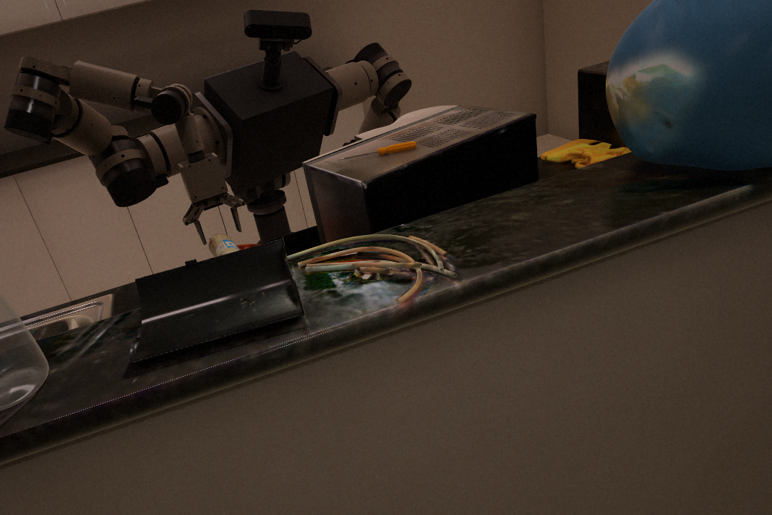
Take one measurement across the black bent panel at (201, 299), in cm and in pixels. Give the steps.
True size ≈ 21.2 cm
Opposite edges: (141, 317), (292, 274)
Size in pixels = √((292 - 141)² + (317 - 274)²) = 157 px
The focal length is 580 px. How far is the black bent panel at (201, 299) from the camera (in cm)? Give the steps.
Depth = focal length × true size / size in pixels = 580 × 21.2 / 157 = 78.3 cm
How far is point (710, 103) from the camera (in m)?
0.720
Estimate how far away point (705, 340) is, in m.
0.889
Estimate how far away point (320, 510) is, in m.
0.816
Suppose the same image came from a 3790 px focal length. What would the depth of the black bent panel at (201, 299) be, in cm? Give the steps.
Depth = focal length × true size / size in pixels = 3790 × 21.2 / 157 = 511.8 cm
